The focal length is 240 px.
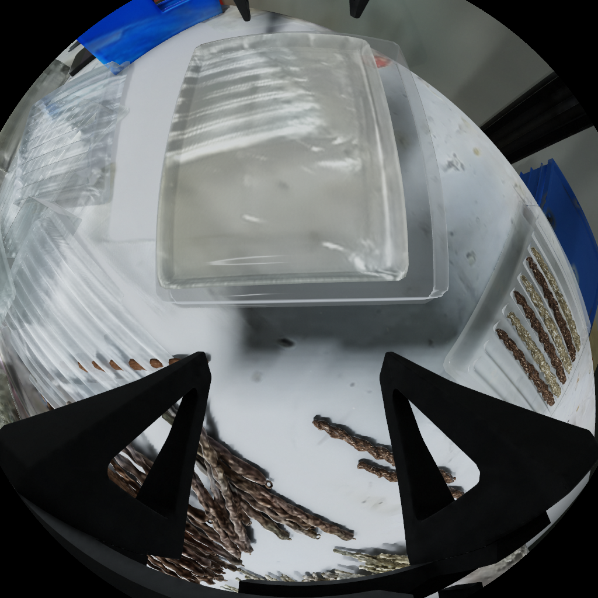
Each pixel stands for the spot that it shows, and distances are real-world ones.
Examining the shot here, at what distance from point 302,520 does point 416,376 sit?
0.177 metres

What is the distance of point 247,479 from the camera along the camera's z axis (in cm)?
13.2

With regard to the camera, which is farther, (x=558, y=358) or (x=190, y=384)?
(x=558, y=358)

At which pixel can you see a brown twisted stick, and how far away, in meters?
(543, 284), 0.109 meters

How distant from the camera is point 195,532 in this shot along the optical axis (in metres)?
0.118

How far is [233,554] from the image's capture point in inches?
4.86

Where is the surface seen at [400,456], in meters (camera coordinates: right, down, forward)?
(0.034, 0.053, 0.062)

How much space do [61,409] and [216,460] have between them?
12.2 cm

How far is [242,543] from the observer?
125mm

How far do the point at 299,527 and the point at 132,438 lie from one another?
0.196 m

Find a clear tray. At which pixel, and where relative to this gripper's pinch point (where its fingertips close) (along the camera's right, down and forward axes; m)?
[90,184], offset (-0.139, -0.104, 0.014)

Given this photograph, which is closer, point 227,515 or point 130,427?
point 130,427

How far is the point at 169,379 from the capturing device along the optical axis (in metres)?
0.057

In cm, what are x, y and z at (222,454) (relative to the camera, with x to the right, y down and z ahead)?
(-5.0, 10.2, 12.6)

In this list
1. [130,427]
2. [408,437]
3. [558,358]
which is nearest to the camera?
[130,427]

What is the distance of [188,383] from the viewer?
0.069 m

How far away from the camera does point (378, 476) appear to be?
0.129m

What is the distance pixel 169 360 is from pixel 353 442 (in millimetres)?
123

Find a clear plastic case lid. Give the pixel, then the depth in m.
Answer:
(288, 179), 0.098 m

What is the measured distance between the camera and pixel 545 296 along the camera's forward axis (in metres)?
0.113
